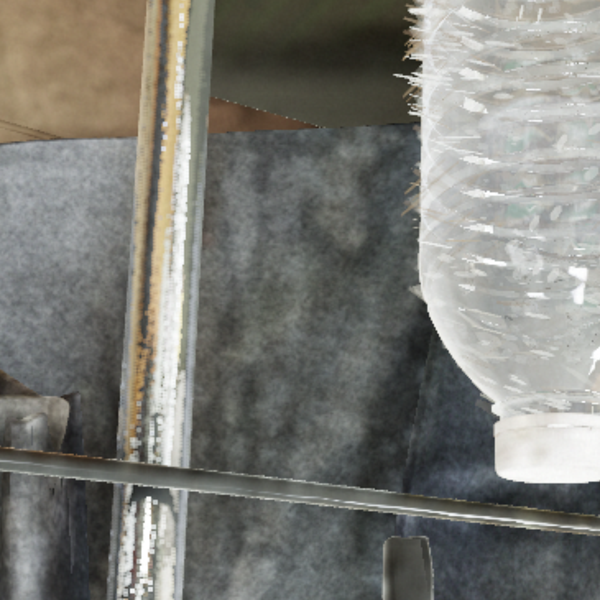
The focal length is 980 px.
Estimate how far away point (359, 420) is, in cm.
42.6
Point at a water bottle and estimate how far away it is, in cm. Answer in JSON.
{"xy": [546, 207], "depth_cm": 20.3}
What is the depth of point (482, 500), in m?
0.341
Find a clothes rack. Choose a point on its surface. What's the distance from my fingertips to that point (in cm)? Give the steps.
Where the fingertips would meet: at (565, 586), depth ≈ 16.8 cm
Clothes rack: at (170, 280), depth ≈ 31.8 cm
Ahead = object depth − fingertip depth = 31.8 − 16.8 = 15.0 cm
Right of the fingertips ≈ -9.3 cm
Down from the fingertips ≈ -7.8 cm
Total distance = √(ahead² + right² + down²) = √(15.0² + (-9.3)² + (-7.8)²) = 19.3 cm
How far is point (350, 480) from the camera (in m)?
0.425
